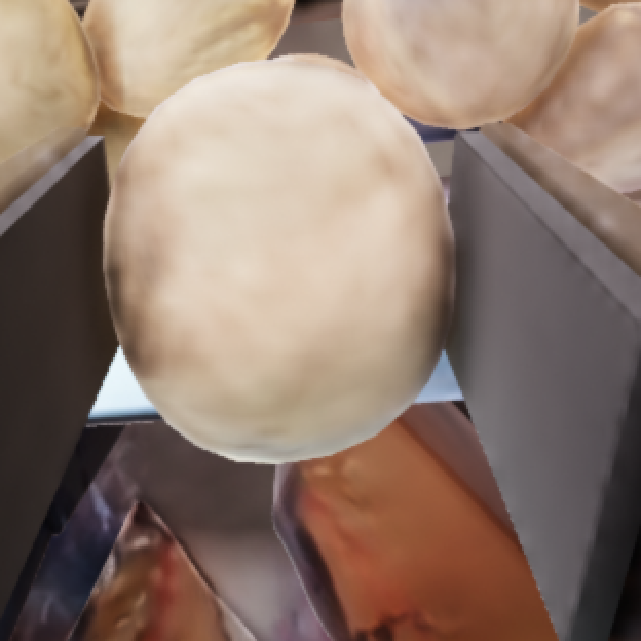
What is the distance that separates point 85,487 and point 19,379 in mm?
811

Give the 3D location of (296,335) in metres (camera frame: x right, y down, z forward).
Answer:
(-0.003, 0.002, 0.074)

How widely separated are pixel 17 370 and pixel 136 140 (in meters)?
0.035

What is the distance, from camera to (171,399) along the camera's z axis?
81 millimetres

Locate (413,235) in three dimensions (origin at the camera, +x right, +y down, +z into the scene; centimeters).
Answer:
(1.0, -1.0, 7.8)

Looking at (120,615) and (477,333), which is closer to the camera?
(477,333)

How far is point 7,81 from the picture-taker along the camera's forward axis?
0.108 meters

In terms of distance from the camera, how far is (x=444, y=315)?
3.31 inches

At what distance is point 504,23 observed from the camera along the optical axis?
117 mm

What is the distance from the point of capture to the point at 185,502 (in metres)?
1.256

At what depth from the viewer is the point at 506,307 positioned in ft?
0.224

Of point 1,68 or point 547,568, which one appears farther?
point 1,68

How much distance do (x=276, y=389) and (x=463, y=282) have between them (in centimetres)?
2.6

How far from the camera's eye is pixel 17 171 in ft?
0.221

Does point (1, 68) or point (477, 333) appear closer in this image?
point (477, 333)

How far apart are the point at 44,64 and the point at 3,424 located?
77 millimetres

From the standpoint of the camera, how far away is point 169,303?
0.249 ft
